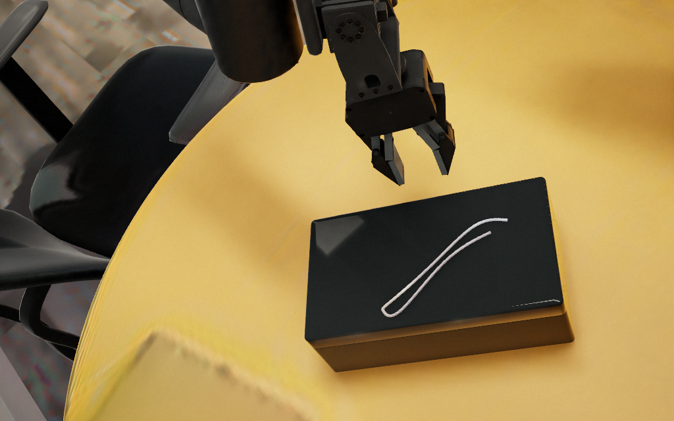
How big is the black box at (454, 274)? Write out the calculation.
True span ≈ 24.7 cm
Edge pixels: (306, 297), (562, 258)
Apparent span = √((562 − 306)² + (297 − 258)²) = 259 px
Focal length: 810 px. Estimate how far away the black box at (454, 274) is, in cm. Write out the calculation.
Distance from the camera = focal length × true span ÷ apparent span = 810 × 24.7 ÷ 259 = 77.2 cm
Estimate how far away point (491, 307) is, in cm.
72.3
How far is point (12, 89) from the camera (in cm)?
152.3
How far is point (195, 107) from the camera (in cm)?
118.0
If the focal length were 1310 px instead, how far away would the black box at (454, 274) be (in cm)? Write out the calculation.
Distance from the camera = focal length × true span ÷ apparent span = 1310 × 24.7 ÷ 259 = 124.9 cm
